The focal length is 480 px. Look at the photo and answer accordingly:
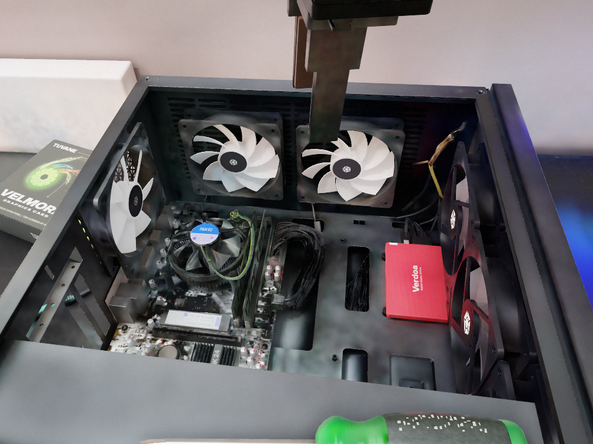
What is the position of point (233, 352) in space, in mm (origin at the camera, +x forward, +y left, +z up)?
(497, 65, -135)

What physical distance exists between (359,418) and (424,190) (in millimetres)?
364

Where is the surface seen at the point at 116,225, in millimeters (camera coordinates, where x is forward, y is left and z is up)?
(466, 179, -3)

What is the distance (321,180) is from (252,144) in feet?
0.321

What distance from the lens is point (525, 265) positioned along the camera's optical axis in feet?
1.148

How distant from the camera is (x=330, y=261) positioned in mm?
590

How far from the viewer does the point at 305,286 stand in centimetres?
56.7

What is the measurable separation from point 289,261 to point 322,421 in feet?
1.080

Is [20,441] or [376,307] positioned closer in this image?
[20,441]

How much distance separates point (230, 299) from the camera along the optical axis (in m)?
0.544

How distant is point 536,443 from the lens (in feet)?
0.932

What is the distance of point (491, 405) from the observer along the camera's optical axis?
0.979 feet

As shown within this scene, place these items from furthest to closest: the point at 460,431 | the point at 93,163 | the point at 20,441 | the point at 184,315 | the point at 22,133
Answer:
the point at 22,133, the point at 184,315, the point at 93,163, the point at 20,441, the point at 460,431

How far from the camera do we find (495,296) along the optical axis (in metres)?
0.380

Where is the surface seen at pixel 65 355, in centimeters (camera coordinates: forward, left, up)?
(32.1, 15.6, -9.0)

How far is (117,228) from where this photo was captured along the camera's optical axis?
18.40 inches

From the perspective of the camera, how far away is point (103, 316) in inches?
22.21

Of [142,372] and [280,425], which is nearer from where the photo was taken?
[280,425]

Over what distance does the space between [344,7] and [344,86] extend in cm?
7.6

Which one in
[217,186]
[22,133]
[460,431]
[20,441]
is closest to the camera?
[460,431]

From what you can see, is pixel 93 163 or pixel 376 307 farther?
pixel 376 307

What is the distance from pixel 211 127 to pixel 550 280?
0.402m

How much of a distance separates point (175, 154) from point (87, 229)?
0.682 ft
